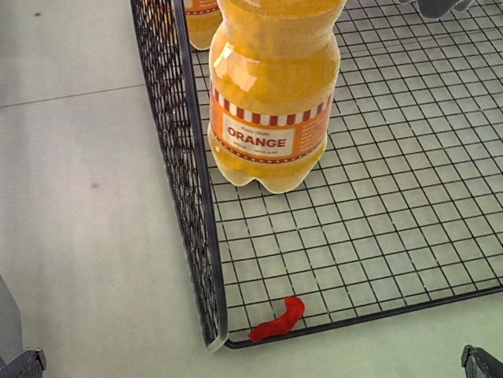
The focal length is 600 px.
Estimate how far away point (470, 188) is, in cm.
33.9
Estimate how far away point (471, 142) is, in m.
0.362
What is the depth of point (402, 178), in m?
0.342
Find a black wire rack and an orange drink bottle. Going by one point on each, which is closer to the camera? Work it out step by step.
Black wire rack: at (218, 293), depth ≈ 20.0 cm
Orange drink bottle: at (283, 118), depth ≈ 27.4 cm
Depths: 20.0 < 27.4
Answer: black wire rack
